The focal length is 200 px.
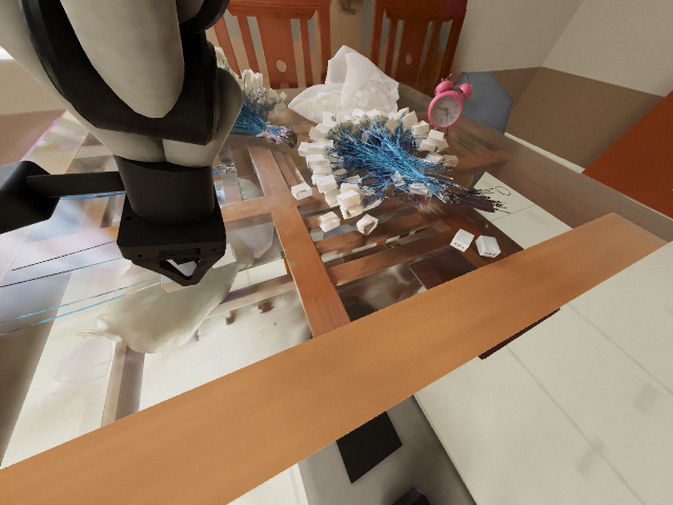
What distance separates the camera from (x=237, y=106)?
4.66 inches

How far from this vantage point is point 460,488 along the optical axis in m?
0.64

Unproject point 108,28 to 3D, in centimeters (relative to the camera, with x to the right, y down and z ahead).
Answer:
(-6.8, -6.7, 6.0)

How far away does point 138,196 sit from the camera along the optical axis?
0.467 ft

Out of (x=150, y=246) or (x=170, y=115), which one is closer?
(x=170, y=115)

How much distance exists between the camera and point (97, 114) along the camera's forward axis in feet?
0.28

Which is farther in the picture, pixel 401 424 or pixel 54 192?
pixel 401 424

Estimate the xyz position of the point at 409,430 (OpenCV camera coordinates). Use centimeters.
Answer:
(25.8, 62.8, 71.3)

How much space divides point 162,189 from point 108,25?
3.94 inches

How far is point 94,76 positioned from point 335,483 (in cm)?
96.0

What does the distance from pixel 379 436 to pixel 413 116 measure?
0.98 metres

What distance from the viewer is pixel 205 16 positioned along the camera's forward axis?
7.8 centimetres

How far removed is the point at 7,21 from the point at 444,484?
3.587 feet

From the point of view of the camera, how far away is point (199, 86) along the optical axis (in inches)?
3.62

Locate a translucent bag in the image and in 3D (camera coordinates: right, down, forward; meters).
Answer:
(346, 82), at (0.025, -0.431, 0.514)

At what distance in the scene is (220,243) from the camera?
0.17 meters

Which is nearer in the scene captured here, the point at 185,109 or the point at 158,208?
the point at 185,109

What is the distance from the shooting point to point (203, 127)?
104 mm

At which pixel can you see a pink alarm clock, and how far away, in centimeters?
(445, 117), 59.4 centimeters
